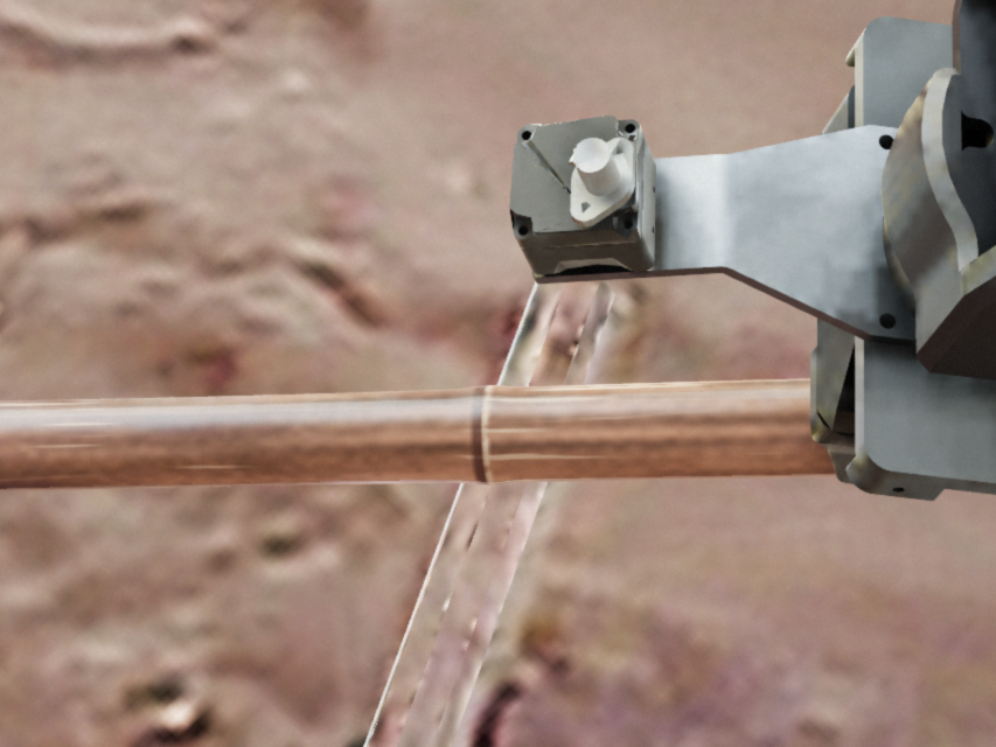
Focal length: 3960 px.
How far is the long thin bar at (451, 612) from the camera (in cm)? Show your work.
True size: about 2.0 cm
Edges: (418, 600), (495, 629)
Size in pixels = sqrt((495 - 418)^2 + (629 - 600)^2) = 82 px
Distance = focal length * true size / size in pixels = 3960 * 2.0 / 82 = 96.6 cm
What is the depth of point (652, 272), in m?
0.794
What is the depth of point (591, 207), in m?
0.776
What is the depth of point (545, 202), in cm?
78.2
